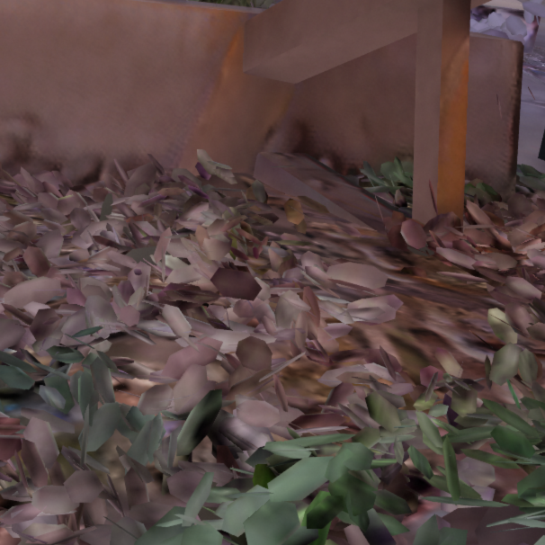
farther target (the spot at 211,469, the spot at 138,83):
The spot at 138,83
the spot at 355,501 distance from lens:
227mm
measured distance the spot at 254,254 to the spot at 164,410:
86mm
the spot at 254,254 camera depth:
375mm
